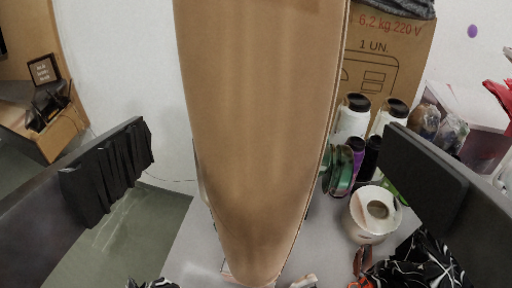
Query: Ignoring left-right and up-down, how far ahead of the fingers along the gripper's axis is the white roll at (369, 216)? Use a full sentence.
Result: The axial distance from the jaws to the white roll at (369, 216) is 182 mm.
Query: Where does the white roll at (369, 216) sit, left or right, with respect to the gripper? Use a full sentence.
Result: To center on the white roll at (369, 216), the arm must translate right.
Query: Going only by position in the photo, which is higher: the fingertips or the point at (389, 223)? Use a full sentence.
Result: In the photo, the fingertips appear higher than the point at (389, 223).
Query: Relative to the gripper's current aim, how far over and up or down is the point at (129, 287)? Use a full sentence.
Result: In its own frame, the gripper should go toward the point at (129, 287) by 191 mm left and 261 mm down.
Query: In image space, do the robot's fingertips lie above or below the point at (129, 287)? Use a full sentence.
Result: In the picture, the robot's fingertips are above the point at (129, 287).
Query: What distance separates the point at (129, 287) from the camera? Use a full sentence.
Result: The distance from the camera to the point at (129, 287) comes out to 227 mm.
